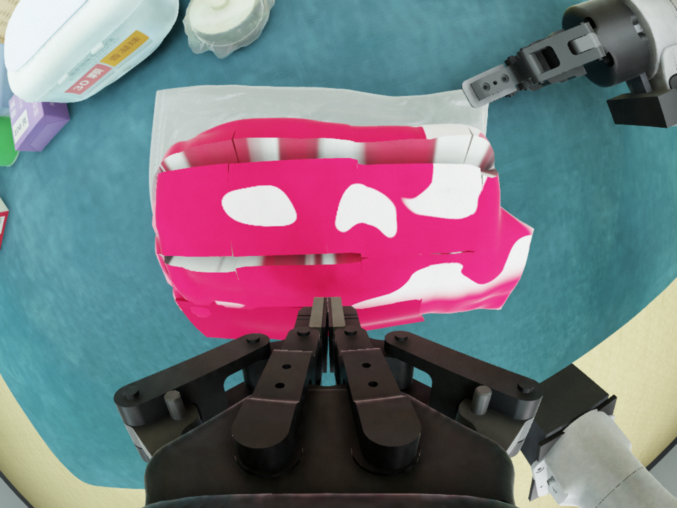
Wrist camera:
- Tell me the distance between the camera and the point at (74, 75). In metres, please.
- 0.154 meters
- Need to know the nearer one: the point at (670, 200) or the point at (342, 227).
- the point at (342, 227)
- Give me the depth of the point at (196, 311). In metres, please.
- 0.189 meters
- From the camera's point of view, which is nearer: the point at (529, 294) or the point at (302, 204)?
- the point at (302, 204)
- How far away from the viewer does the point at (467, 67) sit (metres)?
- 0.235 meters
